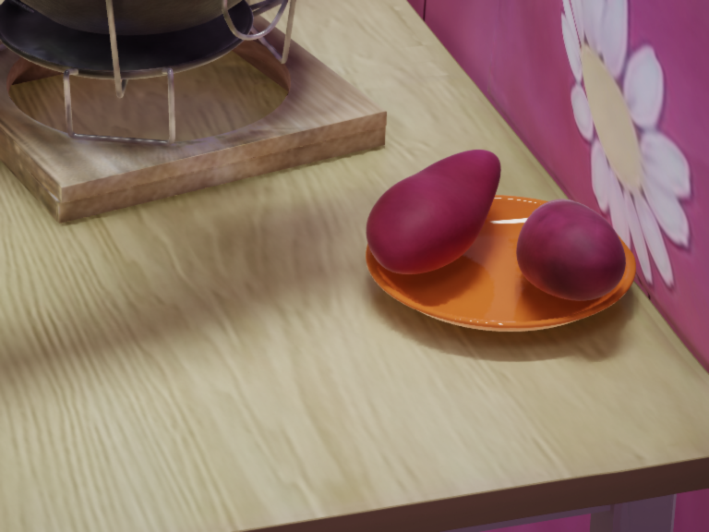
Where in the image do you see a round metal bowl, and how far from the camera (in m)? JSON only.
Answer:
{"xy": [146, 38], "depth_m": 1.770}

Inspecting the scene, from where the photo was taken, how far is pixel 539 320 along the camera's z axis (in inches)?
61.13

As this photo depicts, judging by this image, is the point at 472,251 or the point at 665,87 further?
the point at 472,251

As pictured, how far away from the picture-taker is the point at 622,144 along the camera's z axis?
156.5 cm

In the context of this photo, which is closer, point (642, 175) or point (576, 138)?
point (642, 175)

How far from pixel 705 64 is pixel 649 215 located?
12.9 cm

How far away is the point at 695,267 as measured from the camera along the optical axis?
1522mm

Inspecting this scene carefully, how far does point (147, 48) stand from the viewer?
1.757 meters

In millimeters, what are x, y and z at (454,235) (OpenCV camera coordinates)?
(56, -17, 1584)

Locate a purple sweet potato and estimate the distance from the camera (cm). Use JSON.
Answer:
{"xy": [578, 236], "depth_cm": 154.1}

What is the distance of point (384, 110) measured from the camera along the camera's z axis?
1.770 meters

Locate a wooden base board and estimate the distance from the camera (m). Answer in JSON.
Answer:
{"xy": [79, 184], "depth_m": 1.676}

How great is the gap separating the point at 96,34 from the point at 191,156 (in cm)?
11.9

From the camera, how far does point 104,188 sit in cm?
168.7

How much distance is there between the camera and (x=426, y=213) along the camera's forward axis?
1.578m

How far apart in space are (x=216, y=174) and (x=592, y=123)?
24.3 cm

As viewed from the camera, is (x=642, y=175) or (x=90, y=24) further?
(x=90, y=24)

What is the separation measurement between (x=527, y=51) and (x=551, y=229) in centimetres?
24.1

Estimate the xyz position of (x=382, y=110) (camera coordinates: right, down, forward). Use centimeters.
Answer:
(1.7, -9.7, 177.0)

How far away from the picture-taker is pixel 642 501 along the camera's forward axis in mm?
1526
